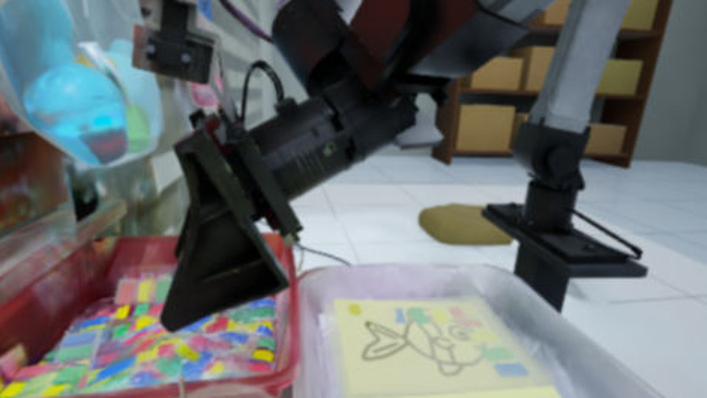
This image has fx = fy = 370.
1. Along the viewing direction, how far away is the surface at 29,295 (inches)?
10.0 inches.
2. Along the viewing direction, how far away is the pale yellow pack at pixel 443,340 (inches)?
9.5 inches.
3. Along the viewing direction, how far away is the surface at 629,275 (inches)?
17.2 inches.
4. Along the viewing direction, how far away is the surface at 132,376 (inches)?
8.9 inches.
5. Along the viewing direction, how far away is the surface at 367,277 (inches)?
12.1 inches.
